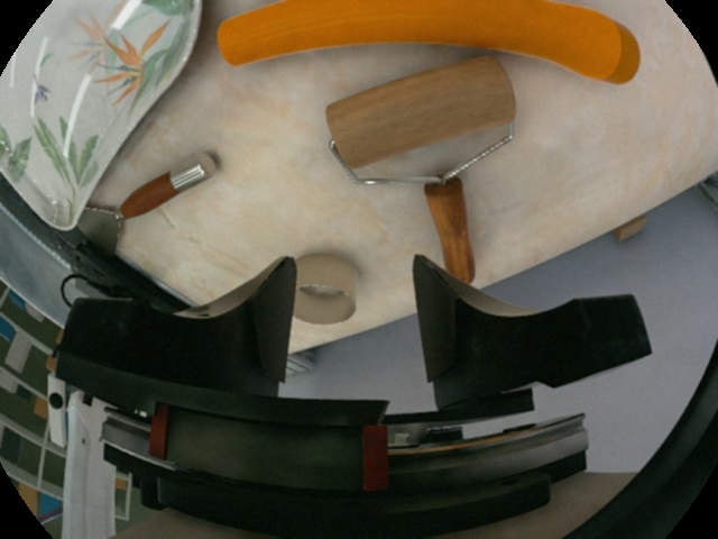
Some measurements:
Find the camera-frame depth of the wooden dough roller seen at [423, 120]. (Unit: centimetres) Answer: about 12.0 centimetres
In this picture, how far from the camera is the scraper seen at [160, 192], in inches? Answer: about 6.7 inches
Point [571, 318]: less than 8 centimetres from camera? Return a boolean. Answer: true
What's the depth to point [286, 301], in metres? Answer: about 0.132 metres
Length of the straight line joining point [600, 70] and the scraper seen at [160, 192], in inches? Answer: about 11.7 inches
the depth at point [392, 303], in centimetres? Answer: about 31.3 centimetres
